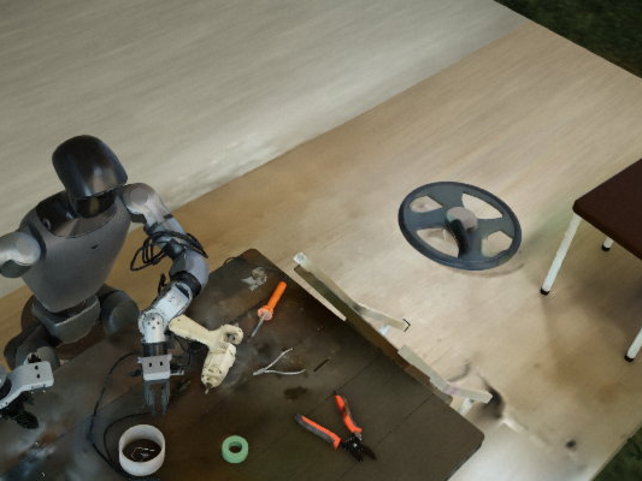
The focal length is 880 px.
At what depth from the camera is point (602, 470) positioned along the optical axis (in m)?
2.892

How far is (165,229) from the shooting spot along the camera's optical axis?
1822 millimetres

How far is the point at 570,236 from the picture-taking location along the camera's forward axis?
306.4 cm

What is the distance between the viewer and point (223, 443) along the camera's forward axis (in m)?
1.751

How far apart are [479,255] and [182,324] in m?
1.597

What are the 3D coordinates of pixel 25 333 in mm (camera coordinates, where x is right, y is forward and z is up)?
(-675, 2010, -213)

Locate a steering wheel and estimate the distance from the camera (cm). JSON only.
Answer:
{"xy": [463, 230], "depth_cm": 329.7}

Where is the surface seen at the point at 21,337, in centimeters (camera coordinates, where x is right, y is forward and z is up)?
(-68.4, 200.6, -22.1)

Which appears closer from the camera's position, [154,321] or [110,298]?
[154,321]

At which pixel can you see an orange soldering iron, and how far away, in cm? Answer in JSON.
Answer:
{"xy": [264, 312], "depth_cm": 199.4}

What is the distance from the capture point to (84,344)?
92.12 inches

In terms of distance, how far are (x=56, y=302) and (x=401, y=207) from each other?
5.798ft

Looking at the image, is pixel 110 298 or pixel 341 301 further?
pixel 110 298

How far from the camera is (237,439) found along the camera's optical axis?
176.0 cm

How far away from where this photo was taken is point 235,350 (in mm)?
1908

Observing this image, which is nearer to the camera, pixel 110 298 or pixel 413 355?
pixel 413 355

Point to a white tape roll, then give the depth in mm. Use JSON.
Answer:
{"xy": [140, 468], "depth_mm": 1676}

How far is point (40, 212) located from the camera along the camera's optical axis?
1724 millimetres

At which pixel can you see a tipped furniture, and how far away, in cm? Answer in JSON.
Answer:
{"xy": [400, 358], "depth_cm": 183.8}

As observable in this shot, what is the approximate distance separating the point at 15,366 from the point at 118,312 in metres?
0.266

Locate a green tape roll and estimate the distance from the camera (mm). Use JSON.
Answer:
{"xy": [235, 457], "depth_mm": 1731}

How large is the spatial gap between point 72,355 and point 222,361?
0.635 m

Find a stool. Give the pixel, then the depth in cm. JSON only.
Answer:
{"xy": [634, 206], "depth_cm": 299.5}
